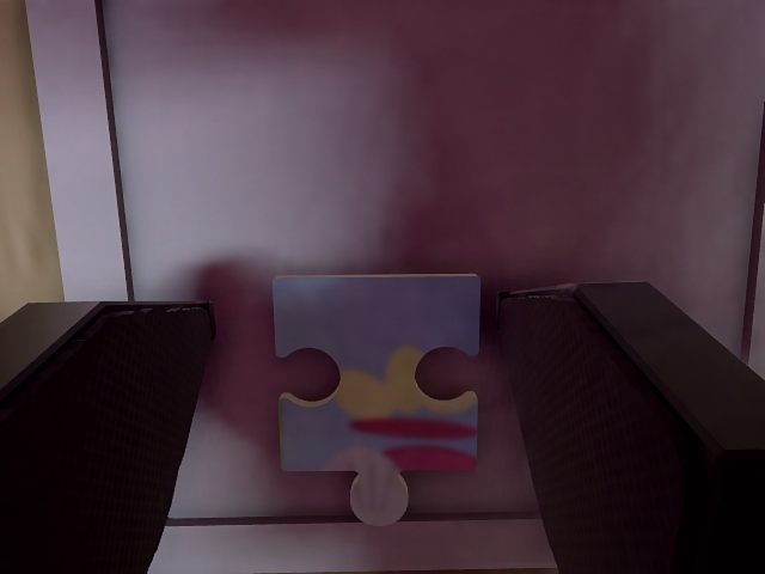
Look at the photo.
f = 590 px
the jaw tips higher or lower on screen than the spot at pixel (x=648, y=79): lower
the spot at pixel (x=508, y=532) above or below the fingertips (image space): below
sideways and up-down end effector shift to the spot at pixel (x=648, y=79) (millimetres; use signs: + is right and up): [40, 33]
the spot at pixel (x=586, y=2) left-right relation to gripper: right
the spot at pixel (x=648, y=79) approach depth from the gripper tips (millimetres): 8
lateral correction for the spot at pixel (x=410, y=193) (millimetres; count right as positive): 7
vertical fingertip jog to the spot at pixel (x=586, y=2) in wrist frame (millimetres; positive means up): 43
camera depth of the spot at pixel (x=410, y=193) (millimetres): 85
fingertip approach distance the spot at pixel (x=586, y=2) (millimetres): 10
